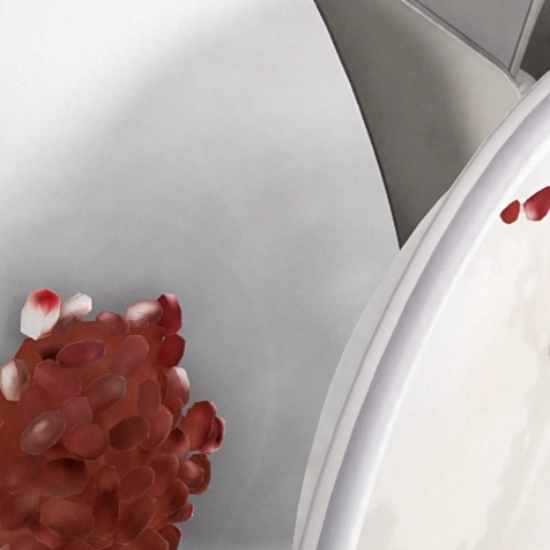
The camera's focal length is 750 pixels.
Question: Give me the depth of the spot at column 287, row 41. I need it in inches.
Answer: ~6.0in

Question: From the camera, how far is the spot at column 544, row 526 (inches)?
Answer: ~7.0in

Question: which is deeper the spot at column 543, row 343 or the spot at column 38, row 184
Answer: The spot at column 543, row 343

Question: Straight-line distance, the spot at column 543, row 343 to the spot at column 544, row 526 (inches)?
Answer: ~1.8in

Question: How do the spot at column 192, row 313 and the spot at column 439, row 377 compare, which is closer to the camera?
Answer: The spot at column 439, row 377

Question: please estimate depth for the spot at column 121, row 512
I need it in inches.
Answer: ~5.8in

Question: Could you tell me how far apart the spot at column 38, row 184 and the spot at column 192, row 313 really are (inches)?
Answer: ~2.0in

